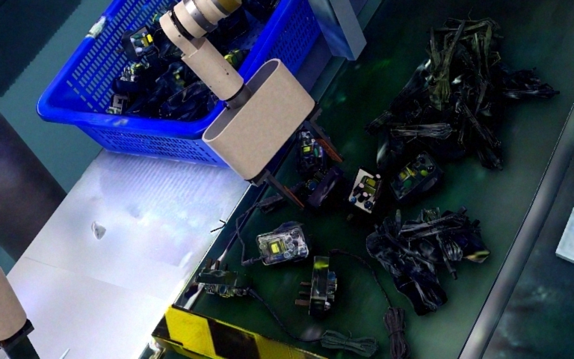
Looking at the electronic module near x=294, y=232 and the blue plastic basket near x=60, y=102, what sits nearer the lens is the electronic module.
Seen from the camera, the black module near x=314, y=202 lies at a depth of 1.38 meters.
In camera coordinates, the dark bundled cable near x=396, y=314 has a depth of 1.22 meters.
